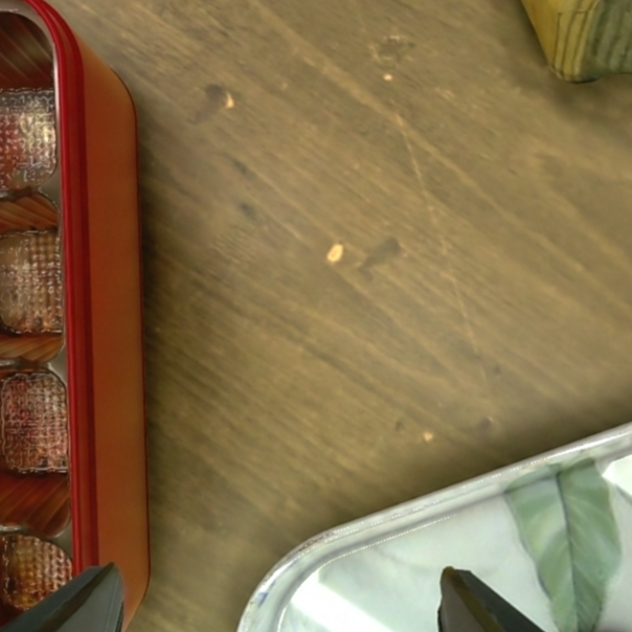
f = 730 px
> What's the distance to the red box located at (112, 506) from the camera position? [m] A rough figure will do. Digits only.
0.19
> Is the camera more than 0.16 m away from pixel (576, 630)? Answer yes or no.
yes
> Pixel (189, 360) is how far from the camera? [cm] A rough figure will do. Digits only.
23
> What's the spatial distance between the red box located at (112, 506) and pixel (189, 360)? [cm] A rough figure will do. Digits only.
5
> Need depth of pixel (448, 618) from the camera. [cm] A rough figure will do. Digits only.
12
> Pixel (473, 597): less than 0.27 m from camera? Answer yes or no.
yes
